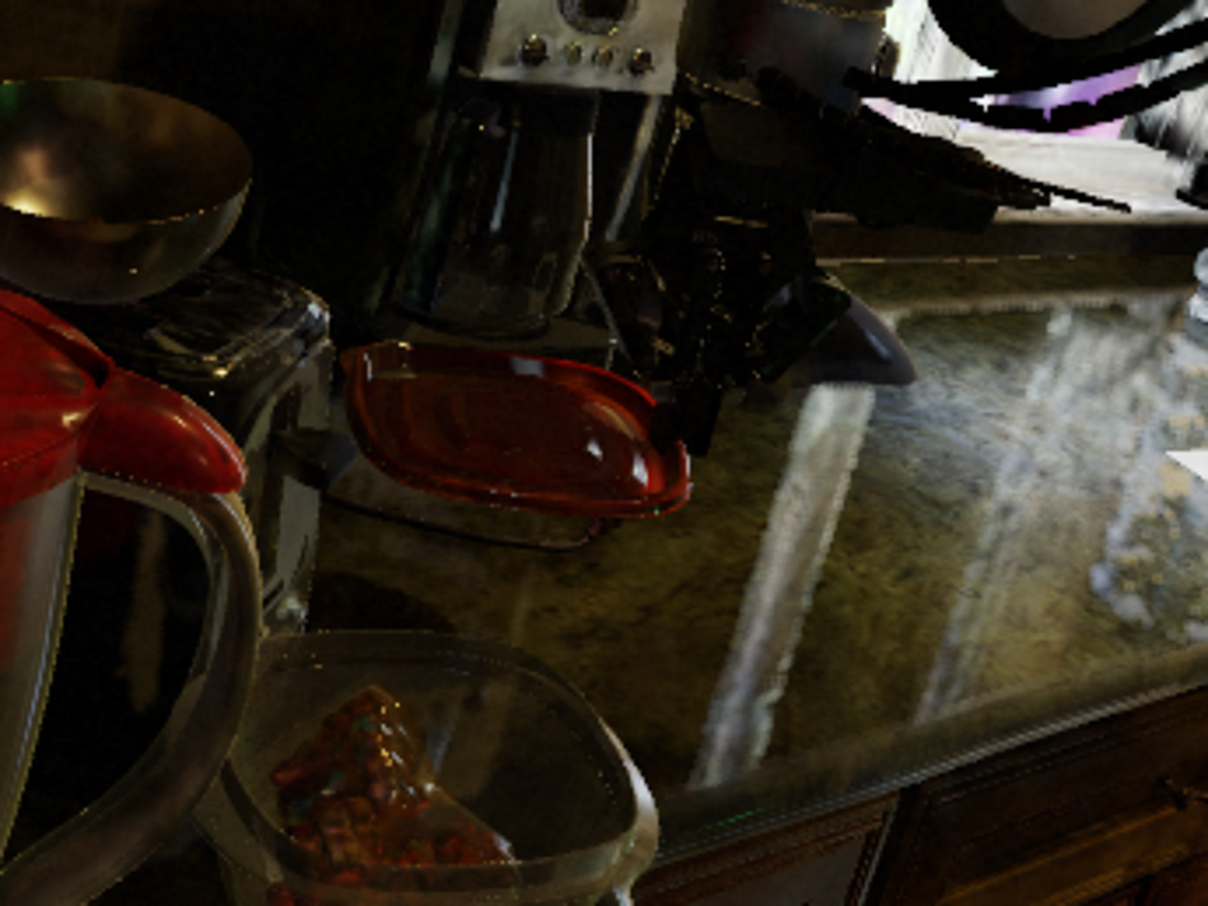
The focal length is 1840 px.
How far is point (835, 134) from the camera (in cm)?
74.1
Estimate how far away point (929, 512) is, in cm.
126.3
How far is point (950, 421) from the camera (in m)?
1.45
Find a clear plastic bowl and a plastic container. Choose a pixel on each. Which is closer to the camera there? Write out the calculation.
Clear plastic bowl: pixel (572, 785), depth ≈ 72.9 cm
Plastic container: pixel (533, 442), depth ≈ 83.7 cm
Depths: 72.9 < 83.7
Closer: clear plastic bowl
